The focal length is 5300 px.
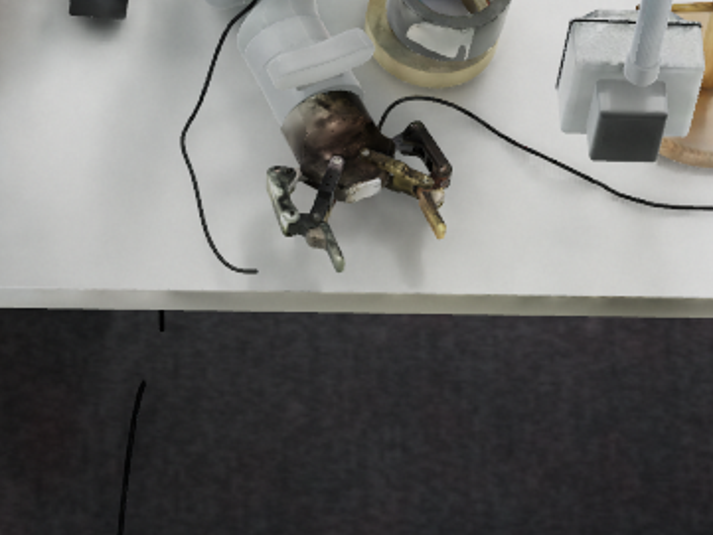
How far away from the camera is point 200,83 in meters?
4.52

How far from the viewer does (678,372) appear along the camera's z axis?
527.0cm

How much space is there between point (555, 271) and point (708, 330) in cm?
86.4

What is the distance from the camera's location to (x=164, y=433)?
5183 mm

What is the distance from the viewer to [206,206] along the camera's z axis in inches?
175.50

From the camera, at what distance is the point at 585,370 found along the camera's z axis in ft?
17.26

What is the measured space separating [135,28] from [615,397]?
89.9 centimetres

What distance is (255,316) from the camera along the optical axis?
17.255 feet

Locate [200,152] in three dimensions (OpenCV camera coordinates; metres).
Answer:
(-0.132, -0.097, 4.484)

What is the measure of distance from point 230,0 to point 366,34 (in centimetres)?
15.3

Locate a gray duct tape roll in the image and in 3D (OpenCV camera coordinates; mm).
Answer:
(413, 18), at (48, -209, 4454)

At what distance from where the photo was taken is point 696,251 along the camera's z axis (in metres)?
4.48

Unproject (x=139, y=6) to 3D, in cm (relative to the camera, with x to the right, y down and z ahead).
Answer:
(-18.6, -22.4, 455.4)

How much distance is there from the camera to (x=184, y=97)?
4.51 m
